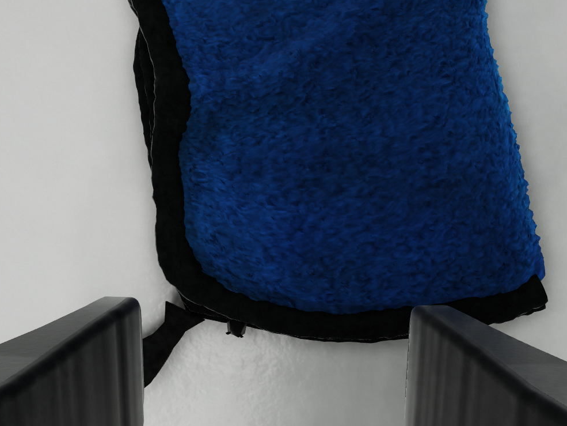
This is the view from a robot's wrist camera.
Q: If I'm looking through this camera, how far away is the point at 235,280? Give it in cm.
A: 17.5 centimeters
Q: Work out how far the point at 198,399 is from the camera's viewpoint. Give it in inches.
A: 7.5 inches
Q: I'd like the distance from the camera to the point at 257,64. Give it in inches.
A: 6.7 inches
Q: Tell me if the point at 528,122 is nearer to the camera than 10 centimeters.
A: No
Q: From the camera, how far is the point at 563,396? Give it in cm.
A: 5.7 centimeters
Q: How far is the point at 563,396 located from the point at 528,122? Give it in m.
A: 0.146 meters
